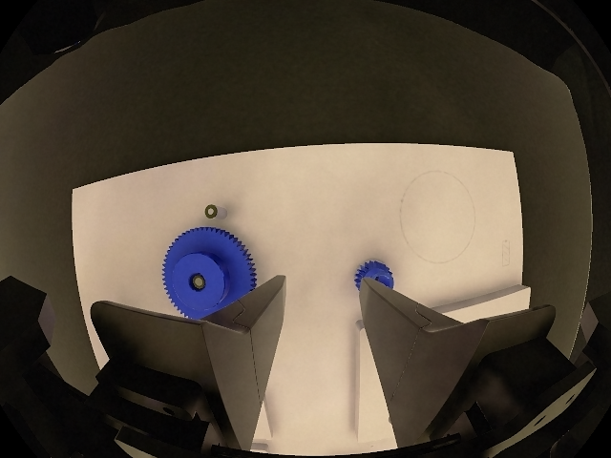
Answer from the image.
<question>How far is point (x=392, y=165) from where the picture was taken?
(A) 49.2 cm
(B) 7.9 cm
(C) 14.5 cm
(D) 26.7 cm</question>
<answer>(C) 14.5 cm</answer>
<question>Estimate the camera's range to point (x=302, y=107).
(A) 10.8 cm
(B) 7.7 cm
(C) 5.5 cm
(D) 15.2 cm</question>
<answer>(D) 15.2 cm</answer>
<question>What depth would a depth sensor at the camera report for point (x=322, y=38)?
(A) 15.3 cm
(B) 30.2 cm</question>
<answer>(A) 15.3 cm</answer>
